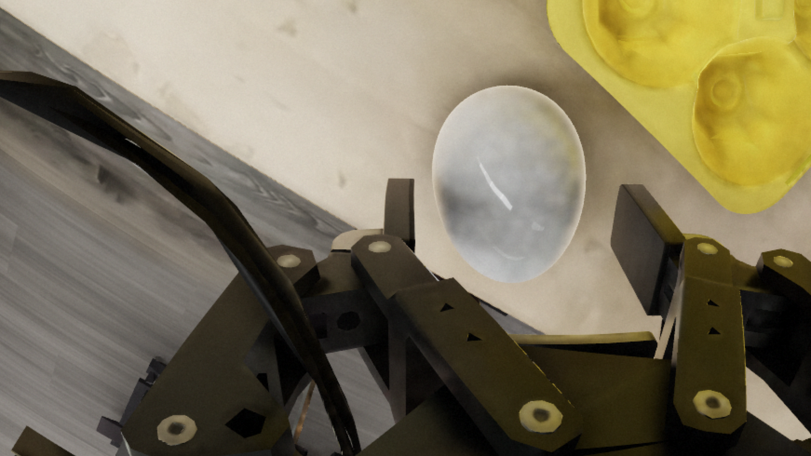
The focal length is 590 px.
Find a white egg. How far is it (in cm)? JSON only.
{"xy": [536, 173], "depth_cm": 14.9}
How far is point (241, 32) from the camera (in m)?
0.17
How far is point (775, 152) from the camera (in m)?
0.17
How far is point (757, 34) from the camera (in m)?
0.15
